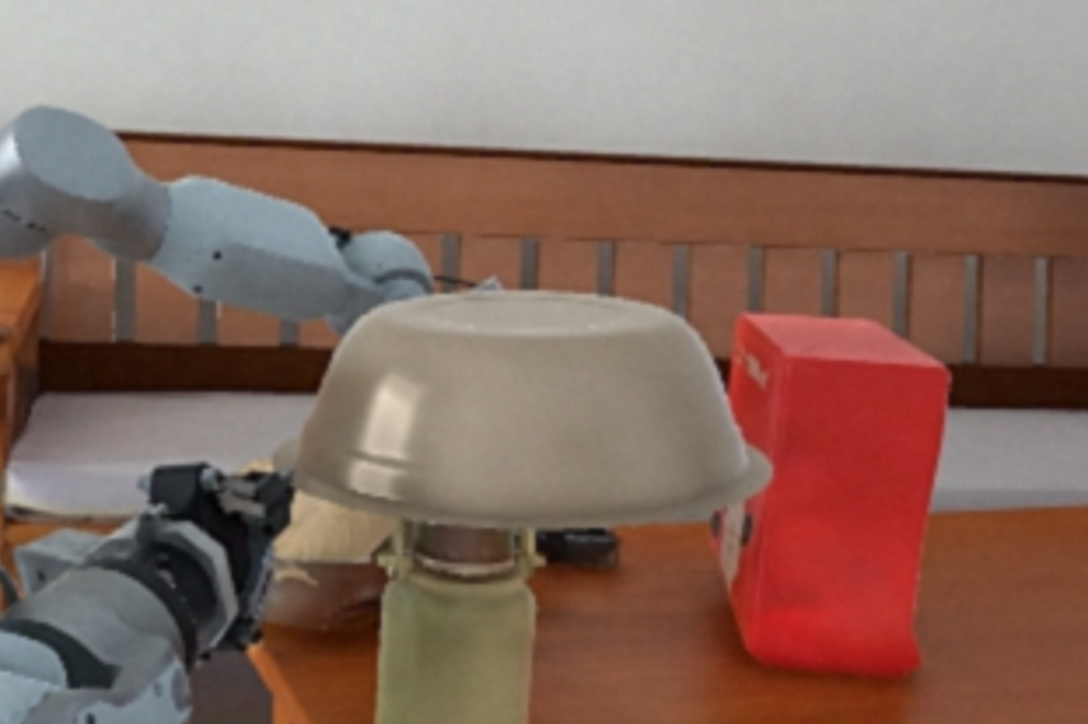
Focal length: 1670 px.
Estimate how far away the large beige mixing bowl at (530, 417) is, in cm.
85.3
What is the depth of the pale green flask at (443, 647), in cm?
111.3
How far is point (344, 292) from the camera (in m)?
1.480
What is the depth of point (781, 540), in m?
1.329
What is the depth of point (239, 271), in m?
1.413
